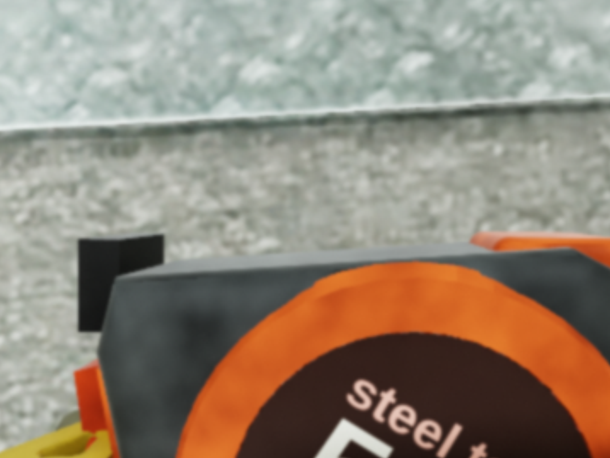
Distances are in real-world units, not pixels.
<question>Between the spot at (350, 77) and the spot at (16, 125), what's the distance? No need to be exact.</question>
<answer>7 cm</answer>
<question>Which would the camera see as farther away: the spot at (91, 387) or the spot at (431, 26)?</question>
<answer>the spot at (431, 26)</answer>
<question>which one is more distant the spot at (559, 295) or the spot at (16, 125)</question>
<answer>the spot at (16, 125)</answer>
<question>Between the spot at (346, 291) and the spot at (350, 77), what's closest to the camera?</question>
<answer>the spot at (346, 291)</answer>
<question>the depth at the spot at (529, 96)? No need to be exact.</question>
<answer>15 cm</answer>
